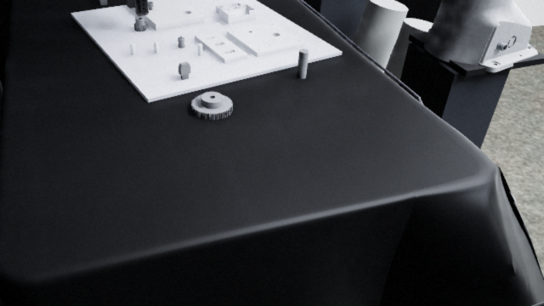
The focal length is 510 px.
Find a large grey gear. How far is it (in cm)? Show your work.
Location: (211, 102)
Edge pixels: (191, 105), (232, 105)
Span in the image = 232 - 191 = 41 px
True span ~ 6.1 cm
Depth = focal length * true span / span in the image = 510 * 6.1 / 41 = 75.9 cm
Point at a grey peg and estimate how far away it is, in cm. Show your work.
Location: (302, 53)
Edge pixels: (301, 79), (304, 49)
Span in the image = sqrt((304 - 301)**2 + (79 - 49)**2) = 30 px
True span ~ 5.1 cm
Depth = focal length * true span / span in the image = 510 * 5.1 / 30 = 86.7 cm
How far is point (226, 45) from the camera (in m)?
0.92
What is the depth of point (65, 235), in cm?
53.9
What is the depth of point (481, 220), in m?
0.66
